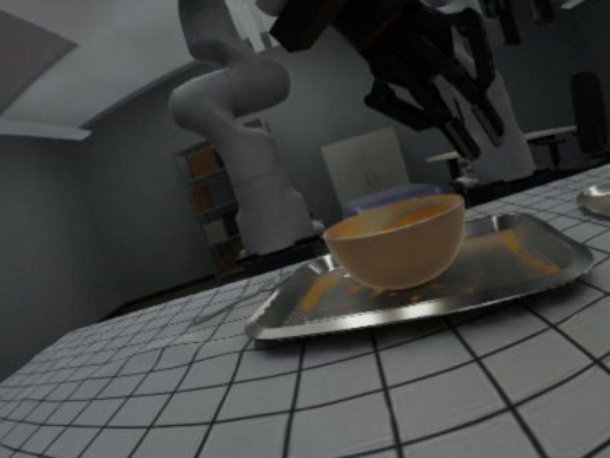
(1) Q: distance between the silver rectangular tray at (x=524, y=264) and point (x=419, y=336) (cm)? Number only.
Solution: 11
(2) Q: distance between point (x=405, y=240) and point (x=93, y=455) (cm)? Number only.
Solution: 24
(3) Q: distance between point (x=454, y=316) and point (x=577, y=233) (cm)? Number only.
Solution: 16
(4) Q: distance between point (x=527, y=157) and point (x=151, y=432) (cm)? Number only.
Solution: 71
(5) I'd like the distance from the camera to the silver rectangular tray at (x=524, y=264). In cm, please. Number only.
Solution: 19
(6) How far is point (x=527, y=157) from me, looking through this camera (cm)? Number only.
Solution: 52
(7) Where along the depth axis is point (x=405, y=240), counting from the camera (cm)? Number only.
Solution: 19
